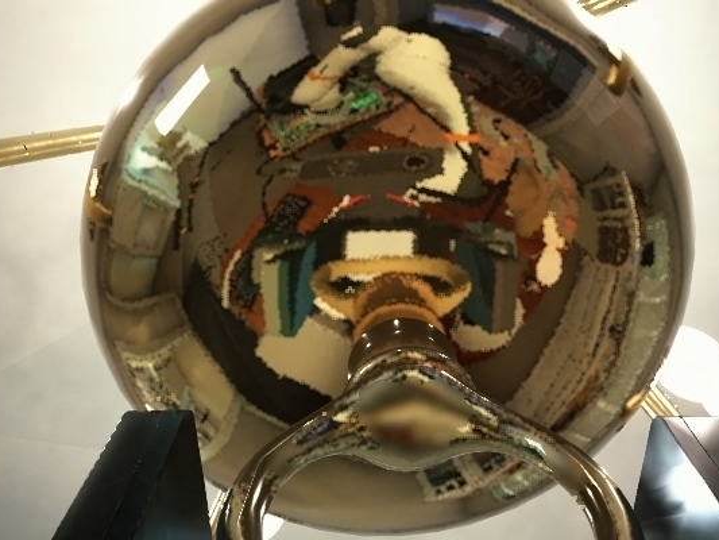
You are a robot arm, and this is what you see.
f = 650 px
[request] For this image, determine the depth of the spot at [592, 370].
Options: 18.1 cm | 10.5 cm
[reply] 10.5 cm
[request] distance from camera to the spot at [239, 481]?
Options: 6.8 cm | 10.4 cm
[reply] 6.8 cm
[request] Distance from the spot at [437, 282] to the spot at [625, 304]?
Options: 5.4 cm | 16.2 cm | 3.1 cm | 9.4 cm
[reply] 3.1 cm
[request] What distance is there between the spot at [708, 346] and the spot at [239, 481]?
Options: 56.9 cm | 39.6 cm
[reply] 39.6 cm
